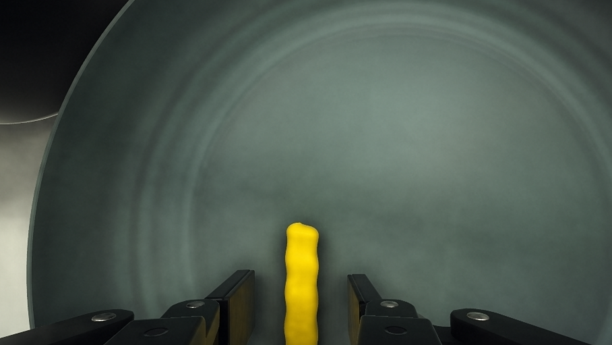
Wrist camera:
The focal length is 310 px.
Q1. Depth reading at the spot at pixel <192, 36>? Give it in millimetres.
A1. About 125 millimeters from the camera.

Q2. How far is the spot at pixel <42, 198> from where the picture was taken? Give it in millimetres.
A2. About 101 millimeters from the camera.

Q3. Estimate depth: the spot at pixel <49, 200>. Give it in millimetres.
A3. It's 103 millimeters away.

Q4. depth from camera for the spot at pixel <108, 55>
Give it in millimetres.
A4. 109 millimeters, roughly.

Q5. Work out how far the spot at pixel <253, 202> is from the camera's viewpoint. Give it in millimetres.
A5. 130 millimeters, roughly.

Q6. Please tell me the depth of the spot at pixel <156, 272> as seen from the camera. Give it in millimetres.
A6. Maybe 124 millimeters.

Q7. Is the separation between the spot at pixel <211, 144> and the camera under 73 millimeters?
A7. no

